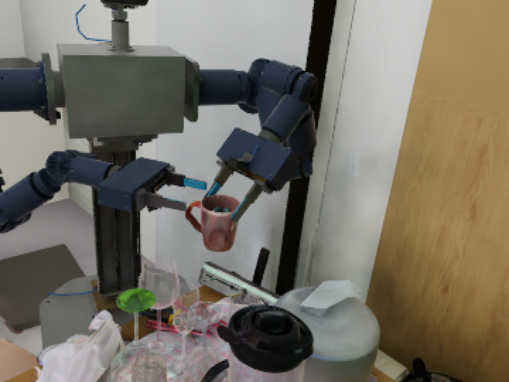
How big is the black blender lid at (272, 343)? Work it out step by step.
Actual size ≈ 14.0 cm
Edge pixels: (244, 307), (293, 369)
Size in the image = √((293 − 244)² + (369 − 307)²) = 79 px
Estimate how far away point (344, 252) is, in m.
1.65
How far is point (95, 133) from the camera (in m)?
1.17
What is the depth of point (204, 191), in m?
1.96
